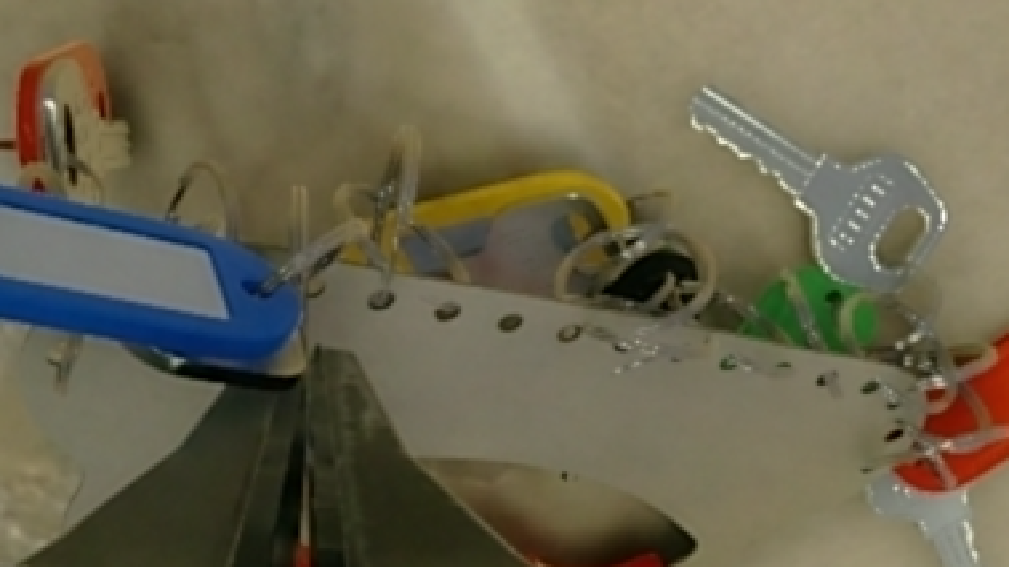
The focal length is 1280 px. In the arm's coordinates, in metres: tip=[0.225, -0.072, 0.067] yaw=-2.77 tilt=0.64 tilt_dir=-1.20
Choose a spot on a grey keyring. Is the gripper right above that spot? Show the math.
Grey keyring: pixel (781, 459)
Where the gripper would land: (305, 286)
Error right in the image ≈ 0.077 m
Error up in the image ≈ -0.041 m
Image right, in the arm's axes = (cos(yaw), sin(yaw)) = (cos(-2.77), sin(-2.77)) = (-0.932, -0.363)
Image up, in the arm's axes = (-sin(yaw), cos(yaw)) = (0.363, -0.932)
Move = error right · image right + error up · image up = 0.077 · (-0.932, -0.363) + (-0.041) · (0.363, -0.932) = (-0.087, 0.010) m
Goal = tip + move = (0.225, -0.072) + (-0.087, 0.010) = (0.138, -0.062) m
Distance to move = √((-0.087)² + 0.010²) = 0.088 m
Lined up (within 0.02 m)? 0.088 ≥ 0.02, so no
